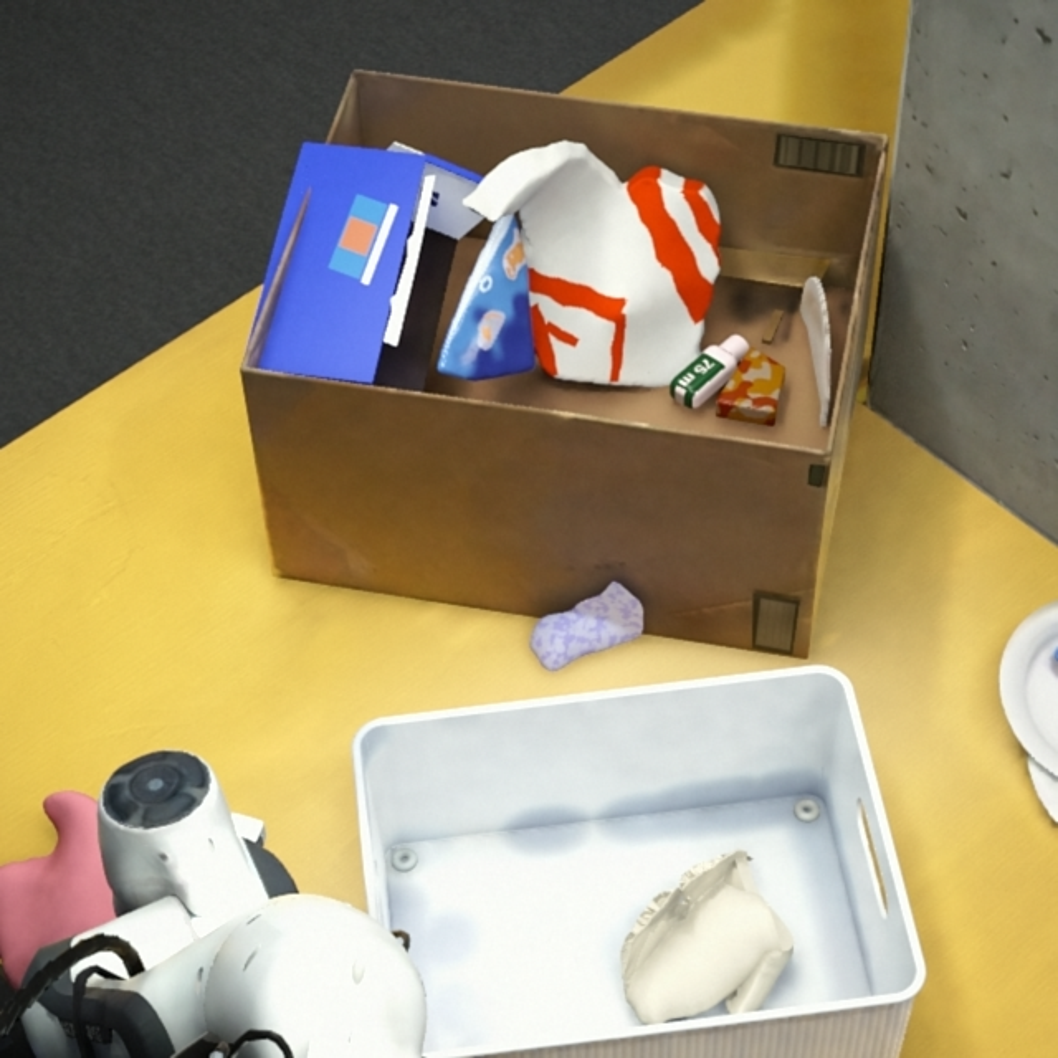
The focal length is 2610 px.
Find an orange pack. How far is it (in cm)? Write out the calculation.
Pixel: (759, 390)
Opposite edges: (729, 381), (781, 393)
Size in pixels = √((781 − 729)² + (393 − 381)²) = 53 px
Real size ≈ 4.7 cm
Depth = focal length × real size / size in pixels = 2610 × 4.7 / 53 = 231.5 cm
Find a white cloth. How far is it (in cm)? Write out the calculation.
Pixel: (719, 936)
Opposite edges: (624, 990), (775, 912)
Size in pixels = √((775 − 624)² + (990 − 912)²) = 170 px
Real size ≈ 12.9 cm
Depth = focal length × real size / size in pixels = 2610 × 12.9 / 170 = 198.1 cm
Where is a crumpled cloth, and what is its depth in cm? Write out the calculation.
Pixel: (600, 624)
Opposite edges: (535, 655), (639, 602)
Size in pixels = √((639 − 535)² + (655 − 602)²) = 117 px
Real size ≈ 10.1 cm
Depth = focal length × real size / size in pixels = 2610 × 10.1 / 117 = 225.3 cm
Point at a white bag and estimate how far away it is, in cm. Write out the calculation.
Pixel: (637, 306)
Opposite edges: (557, 378), (607, 167)
Size in pixels = √((607 − 557)² + (378 − 167)²) = 217 px
Real size ≈ 18.5 cm
Depth = focal length × real size / size in pixels = 2610 × 18.5 / 217 = 222.5 cm
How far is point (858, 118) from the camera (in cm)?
262.0
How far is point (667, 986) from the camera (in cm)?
195.9
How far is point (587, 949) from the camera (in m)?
2.010
